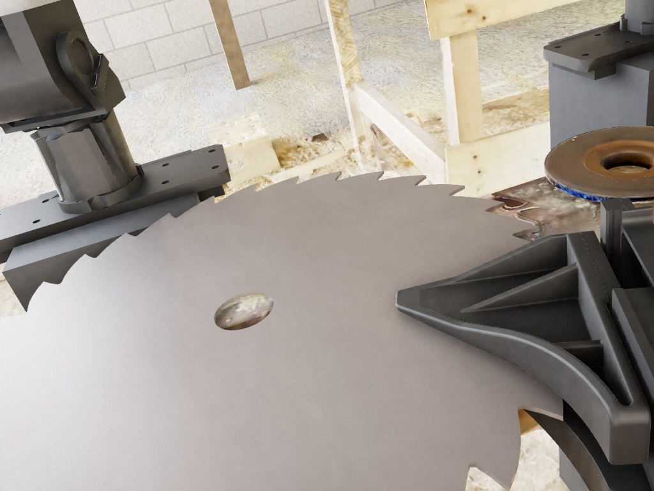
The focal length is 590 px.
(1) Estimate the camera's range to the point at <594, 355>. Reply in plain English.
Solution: 19.7 centimetres or so.
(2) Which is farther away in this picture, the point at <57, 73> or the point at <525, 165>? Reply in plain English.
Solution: The point at <525, 165>, I'd say.
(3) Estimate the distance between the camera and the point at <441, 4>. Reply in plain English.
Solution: It's 98.8 centimetres away.
